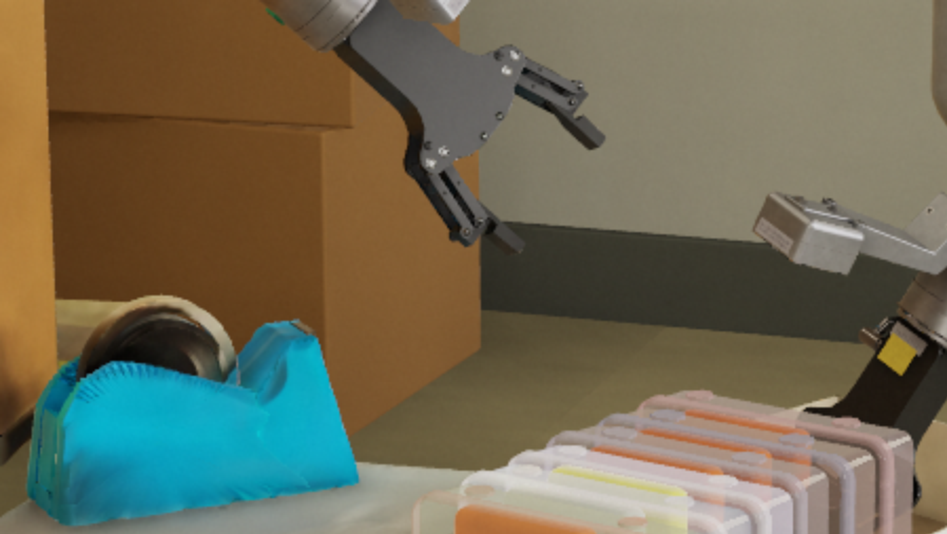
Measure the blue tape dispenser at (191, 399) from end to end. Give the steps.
Real size ≈ 17.6 cm
Opposite edges: (33, 422), (328, 380)
Size in the image = √((328 - 33)² + (422 - 380)²) = 298 px
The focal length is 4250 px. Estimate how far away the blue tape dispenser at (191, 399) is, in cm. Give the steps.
Depth = focal length · real size / size in the image = 4250 · 17.6 / 298 = 251.0 cm
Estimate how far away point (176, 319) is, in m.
2.500
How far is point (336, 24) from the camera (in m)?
2.303
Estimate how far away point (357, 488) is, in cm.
254.1
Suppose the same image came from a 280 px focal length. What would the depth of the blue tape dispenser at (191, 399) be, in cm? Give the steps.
Depth = focal length · real size / size in the image = 280 · 17.6 / 298 = 16.5 cm
